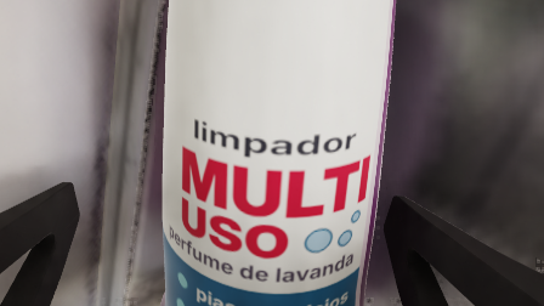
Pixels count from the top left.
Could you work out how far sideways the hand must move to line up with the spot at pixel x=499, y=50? 3 inches right
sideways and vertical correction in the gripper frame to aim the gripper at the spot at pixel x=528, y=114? 3 inches right / 1 inch up
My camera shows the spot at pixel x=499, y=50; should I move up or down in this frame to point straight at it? Up
